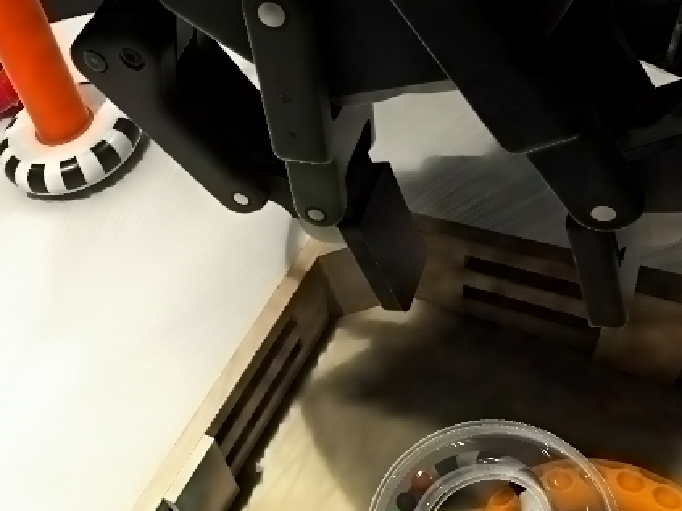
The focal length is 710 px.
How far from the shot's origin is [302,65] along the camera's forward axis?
0.13 m

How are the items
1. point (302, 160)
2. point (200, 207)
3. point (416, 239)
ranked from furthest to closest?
point (200, 207)
point (416, 239)
point (302, 160)

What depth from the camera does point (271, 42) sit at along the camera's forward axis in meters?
0.13

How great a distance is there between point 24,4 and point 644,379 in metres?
0.37

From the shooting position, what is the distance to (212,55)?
17.0 cm

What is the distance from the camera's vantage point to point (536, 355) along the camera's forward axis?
34.7cm

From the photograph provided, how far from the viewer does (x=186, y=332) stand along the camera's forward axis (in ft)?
1.23

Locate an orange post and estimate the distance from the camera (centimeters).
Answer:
(76, 115), 45.0 centimeters

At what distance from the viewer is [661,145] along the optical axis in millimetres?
137

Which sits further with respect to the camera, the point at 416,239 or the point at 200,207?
the point at 200,207

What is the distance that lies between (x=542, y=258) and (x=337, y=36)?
20.4 centimetres

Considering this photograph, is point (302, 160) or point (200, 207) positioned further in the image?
point (200, 207)

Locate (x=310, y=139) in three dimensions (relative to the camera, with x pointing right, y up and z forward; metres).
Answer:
(-0.007, 0.023, 0.145)

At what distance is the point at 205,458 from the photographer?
0.27 metres

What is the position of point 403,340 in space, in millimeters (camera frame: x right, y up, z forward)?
(27, -42, 357)

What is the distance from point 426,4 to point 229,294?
0.29 m

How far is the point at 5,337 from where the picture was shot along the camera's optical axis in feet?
1.25

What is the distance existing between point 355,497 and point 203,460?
7.3 centimetres
